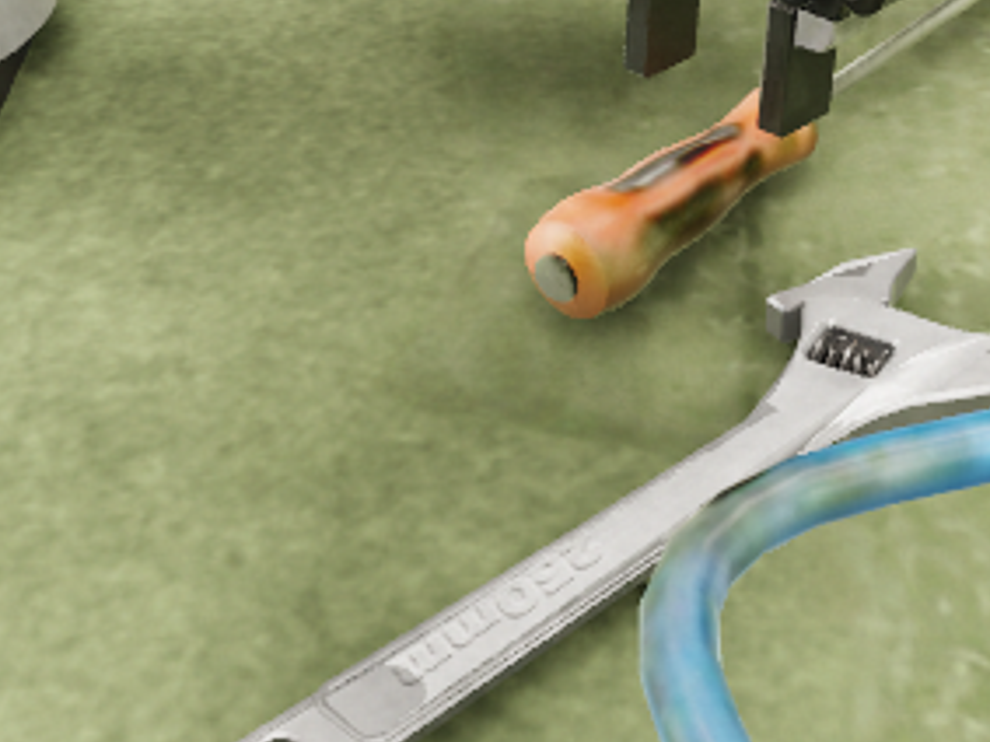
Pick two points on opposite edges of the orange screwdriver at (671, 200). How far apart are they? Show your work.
Real span ≈ 2.7 cm
Edge pixels: (640, 161), (700, 237)
Span in pixels = √((700 − 640)² + (237 − 161)²) = 97 px
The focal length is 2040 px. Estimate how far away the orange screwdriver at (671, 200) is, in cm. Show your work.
Distance = focal length × real span / span in pixels = 2040 × 2.7 / 97 = 56.8 cm
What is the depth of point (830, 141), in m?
0.620
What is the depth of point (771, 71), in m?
0.525
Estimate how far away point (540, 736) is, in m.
0.432
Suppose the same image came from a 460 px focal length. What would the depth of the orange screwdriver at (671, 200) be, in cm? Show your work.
Distance = focal length × real span / span in pixels = 460 × 2.7 / 97 = 12.8 cm
